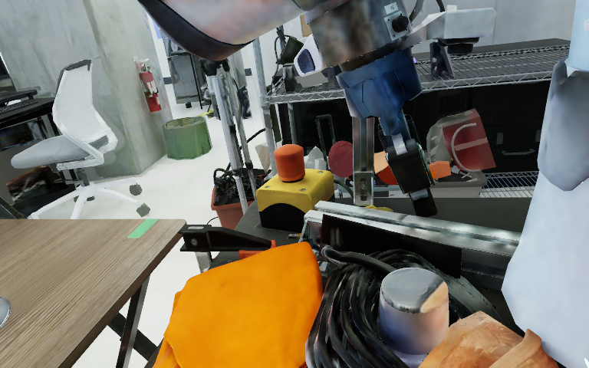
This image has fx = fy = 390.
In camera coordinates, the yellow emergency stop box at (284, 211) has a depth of 47.8 cm.
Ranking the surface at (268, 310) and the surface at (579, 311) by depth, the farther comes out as the surface at (268, 310).
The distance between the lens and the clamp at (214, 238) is 43.0 cm.
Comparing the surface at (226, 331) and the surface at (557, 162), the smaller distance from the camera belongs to the surface at (557, 162).
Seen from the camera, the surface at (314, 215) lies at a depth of 41.2 cm.
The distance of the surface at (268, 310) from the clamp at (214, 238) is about 14.7 cm.
